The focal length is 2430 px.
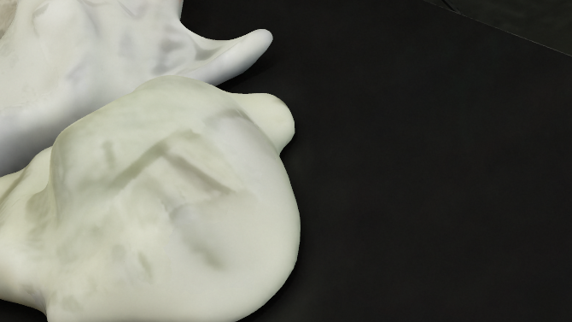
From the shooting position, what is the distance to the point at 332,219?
1306 millimetres

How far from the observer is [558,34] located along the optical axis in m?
2.93

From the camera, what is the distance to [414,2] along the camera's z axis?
148.7 centimetres

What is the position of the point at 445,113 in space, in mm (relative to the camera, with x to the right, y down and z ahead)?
(89, -27, 1363)

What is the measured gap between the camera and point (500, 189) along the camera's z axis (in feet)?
4.20

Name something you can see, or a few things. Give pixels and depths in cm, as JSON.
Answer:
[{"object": "crumpled cloth", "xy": [156, 166], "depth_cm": 128.8}]

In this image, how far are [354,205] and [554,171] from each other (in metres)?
0.11

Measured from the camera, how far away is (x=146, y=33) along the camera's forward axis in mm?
1475

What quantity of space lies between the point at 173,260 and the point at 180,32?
0.886 feet

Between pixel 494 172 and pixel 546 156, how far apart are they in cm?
2.9

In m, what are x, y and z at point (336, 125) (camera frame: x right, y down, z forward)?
(0.029, -0.020, 1.390)

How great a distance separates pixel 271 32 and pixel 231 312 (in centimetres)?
32.1

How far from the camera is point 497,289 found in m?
1.20

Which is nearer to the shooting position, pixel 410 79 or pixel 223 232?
pixel 223 232

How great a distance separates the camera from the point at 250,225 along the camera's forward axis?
4.164ft

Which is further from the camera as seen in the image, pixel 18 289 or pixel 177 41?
pixel 177 41

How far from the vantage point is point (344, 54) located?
1.46m
